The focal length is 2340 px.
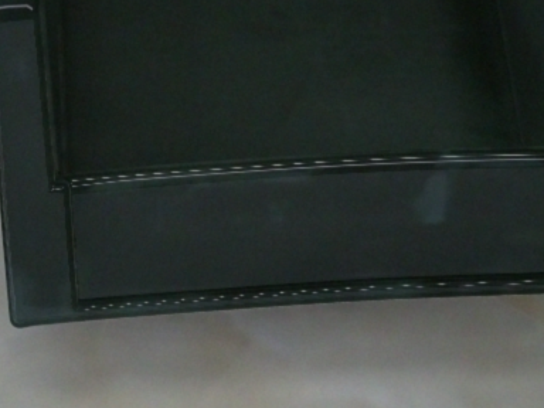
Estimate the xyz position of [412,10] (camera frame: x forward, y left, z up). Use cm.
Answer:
(52.2, -3.1, 4.3)

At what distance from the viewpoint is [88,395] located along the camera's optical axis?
470 mm

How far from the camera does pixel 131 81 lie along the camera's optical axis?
509 millimetres

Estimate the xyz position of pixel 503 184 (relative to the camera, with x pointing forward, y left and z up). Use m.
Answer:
(0.449, -0.044, 0.004)

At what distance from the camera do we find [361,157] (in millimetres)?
446

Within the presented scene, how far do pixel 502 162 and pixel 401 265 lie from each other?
2.8 centimetres

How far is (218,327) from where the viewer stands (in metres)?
0.479

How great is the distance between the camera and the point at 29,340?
1.563 ft

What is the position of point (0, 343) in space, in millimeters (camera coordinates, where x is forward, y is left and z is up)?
(476, 55, -28)

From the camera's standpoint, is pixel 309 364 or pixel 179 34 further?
pixel 179 34

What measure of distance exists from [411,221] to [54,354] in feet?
0.262

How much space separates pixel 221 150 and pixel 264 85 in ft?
0.064

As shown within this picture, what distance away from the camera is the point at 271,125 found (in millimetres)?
503

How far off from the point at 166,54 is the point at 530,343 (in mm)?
103

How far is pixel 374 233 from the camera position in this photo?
1.478 ft

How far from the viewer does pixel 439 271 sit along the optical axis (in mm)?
454

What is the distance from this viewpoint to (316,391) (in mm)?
472
